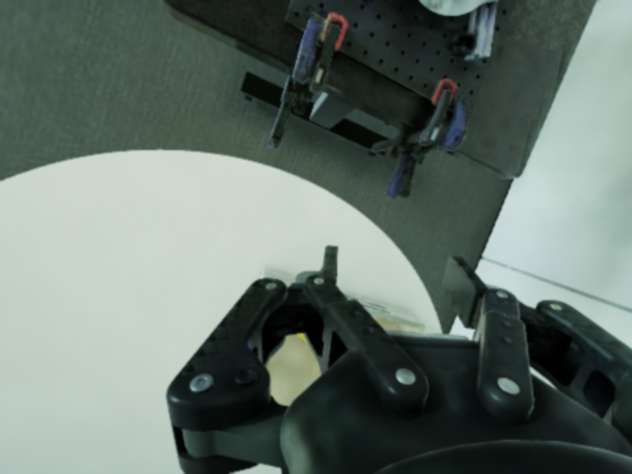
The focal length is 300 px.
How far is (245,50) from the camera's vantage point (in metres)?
0.428

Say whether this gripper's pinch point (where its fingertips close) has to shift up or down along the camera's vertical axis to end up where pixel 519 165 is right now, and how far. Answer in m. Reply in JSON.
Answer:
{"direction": "up", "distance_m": 0.140}

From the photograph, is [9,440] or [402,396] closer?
[402,396]

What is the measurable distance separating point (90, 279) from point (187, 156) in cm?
23.6

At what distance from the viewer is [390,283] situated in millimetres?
559

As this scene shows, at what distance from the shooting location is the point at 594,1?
47.1cm

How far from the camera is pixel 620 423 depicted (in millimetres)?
74

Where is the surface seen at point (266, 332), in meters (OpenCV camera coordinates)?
(-0.019, 0.038, 0.120)

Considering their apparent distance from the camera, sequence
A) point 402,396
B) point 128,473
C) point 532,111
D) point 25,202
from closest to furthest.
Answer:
point 402,396 < point 25,202 < point 532,111 < point 128,473

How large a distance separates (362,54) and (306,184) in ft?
0.674

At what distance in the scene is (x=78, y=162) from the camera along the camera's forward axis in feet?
1.475

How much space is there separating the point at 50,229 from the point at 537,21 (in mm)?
809

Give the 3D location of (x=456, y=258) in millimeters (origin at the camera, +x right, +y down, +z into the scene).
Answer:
(75, 12, 155)

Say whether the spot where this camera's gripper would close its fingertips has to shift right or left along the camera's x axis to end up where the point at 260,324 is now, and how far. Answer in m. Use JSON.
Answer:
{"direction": "left", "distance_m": 0.061}

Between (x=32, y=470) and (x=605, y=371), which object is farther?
(x=32, y=470)

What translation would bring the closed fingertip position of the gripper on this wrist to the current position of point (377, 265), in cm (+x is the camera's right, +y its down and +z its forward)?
(7.2, 3.8, 37.6)

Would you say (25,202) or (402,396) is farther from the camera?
(25,202)

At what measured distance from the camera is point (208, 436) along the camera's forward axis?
0.075 metres

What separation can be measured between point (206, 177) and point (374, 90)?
0.286 m

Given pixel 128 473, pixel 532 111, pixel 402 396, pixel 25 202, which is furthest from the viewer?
pixel 128 473

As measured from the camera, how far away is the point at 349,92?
1.431 feet

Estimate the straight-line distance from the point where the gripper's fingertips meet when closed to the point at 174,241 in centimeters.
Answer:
40.9

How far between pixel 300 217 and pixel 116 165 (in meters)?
0.276

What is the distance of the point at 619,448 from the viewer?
63mm

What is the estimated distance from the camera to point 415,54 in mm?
429

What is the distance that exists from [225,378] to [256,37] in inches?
17.58

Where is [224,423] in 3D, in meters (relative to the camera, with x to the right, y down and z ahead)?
(-0.021, 0.045, 0.074)
